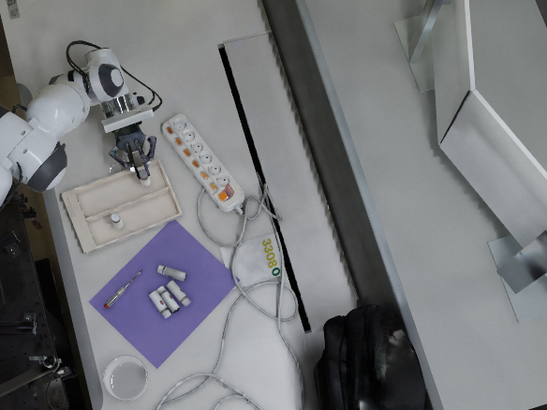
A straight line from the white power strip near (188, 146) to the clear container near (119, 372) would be 0.64m long.
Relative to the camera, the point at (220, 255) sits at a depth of 2.41m.
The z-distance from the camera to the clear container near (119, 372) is 2.30m.
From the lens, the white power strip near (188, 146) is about 2.46m away.
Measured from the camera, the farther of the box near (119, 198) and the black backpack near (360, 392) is the box.
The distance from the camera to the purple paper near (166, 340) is 2.33m.
